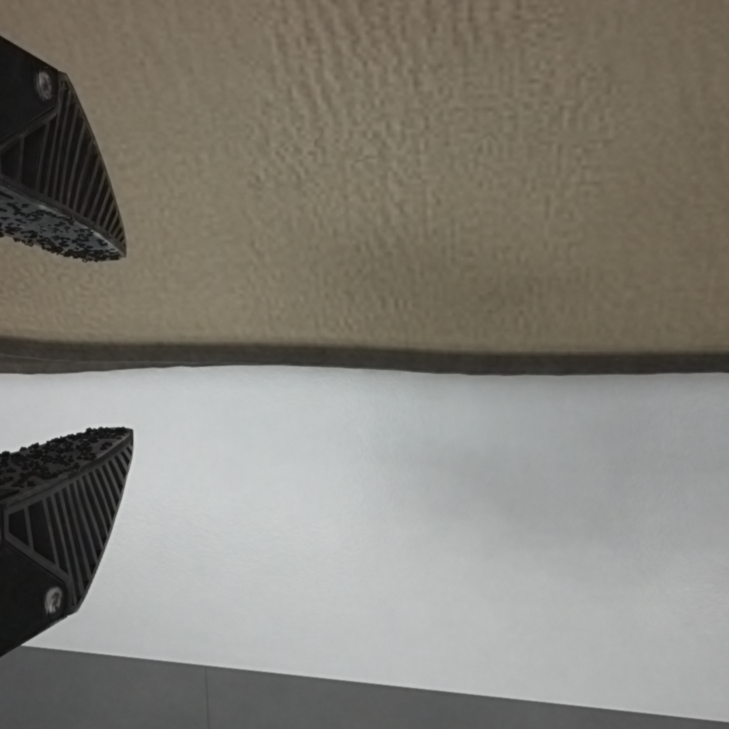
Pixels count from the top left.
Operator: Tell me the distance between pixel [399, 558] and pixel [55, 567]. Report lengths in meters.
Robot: 0.22 m
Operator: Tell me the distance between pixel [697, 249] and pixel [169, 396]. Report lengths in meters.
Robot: 0.21 m
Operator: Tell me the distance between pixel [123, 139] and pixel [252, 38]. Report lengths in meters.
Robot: 0.06 m
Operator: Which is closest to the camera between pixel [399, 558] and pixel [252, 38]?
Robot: Pixel [252, 38]
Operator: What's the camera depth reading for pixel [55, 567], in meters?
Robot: 0.15 m
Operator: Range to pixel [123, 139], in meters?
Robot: 0.27 m
